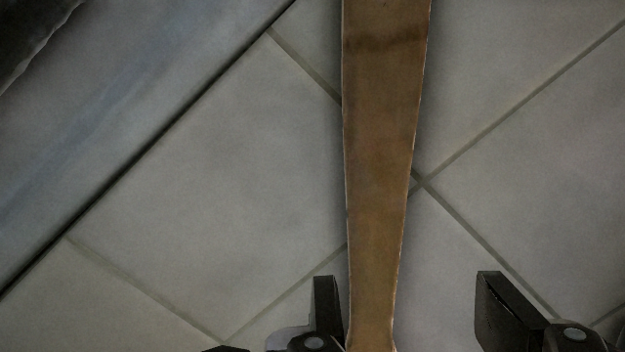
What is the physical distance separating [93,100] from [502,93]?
14.5 cm

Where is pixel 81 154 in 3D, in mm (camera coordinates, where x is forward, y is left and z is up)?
(200, 84, 8)

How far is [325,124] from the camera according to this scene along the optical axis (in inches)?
7.67

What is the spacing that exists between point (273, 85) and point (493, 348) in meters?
0.106

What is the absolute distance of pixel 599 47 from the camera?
187 millimetres

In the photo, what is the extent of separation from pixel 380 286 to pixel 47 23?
0.491ft

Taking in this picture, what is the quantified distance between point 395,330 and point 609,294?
94 mm

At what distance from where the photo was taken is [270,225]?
0.213 metres

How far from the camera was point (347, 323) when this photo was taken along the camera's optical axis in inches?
9.38

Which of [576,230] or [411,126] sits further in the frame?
[576,230]

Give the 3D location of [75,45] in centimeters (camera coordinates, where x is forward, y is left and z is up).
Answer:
(18.7, 8.1, 4.4)

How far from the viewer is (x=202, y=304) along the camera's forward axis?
0.753ft

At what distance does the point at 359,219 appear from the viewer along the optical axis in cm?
20.2

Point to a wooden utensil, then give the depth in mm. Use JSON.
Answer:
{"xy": [369, 66], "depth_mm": 176}

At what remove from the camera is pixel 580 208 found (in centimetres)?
21.7

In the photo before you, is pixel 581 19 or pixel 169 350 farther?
pixel 169 350

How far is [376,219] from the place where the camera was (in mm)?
203

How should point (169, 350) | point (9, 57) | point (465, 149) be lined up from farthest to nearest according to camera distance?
point (169, 350) → point (465, 149) → point (9, 57)
